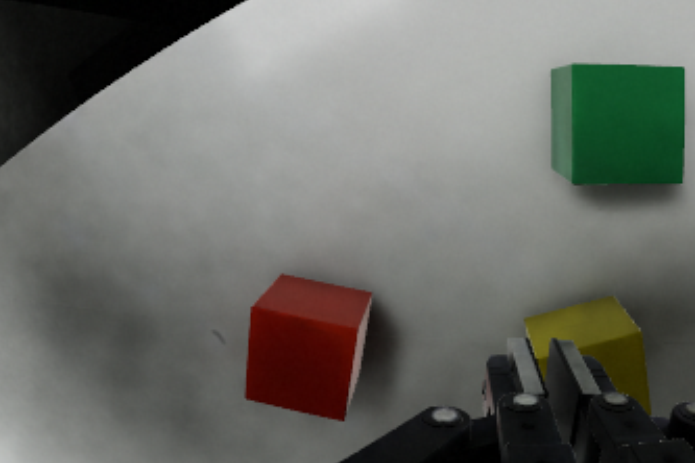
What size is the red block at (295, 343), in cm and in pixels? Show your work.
Real size ≈ 5.2 cm
Endpoints: (248, 334), (360, 357)
Apparent size = √((360 - 248)² + (357 - 334)²) = 114 px
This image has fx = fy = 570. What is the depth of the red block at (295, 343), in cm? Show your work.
Distance = focal length · real size / apparent size = 570 · 5.2 / 114 = 26.0 cm
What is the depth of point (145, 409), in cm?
31.4
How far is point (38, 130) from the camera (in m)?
1.01
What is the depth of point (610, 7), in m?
0.25
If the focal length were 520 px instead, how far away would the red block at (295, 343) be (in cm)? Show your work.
Distance = focal length · real size / apparent size = 520 · 5.2 / 114 = 23.7 cm
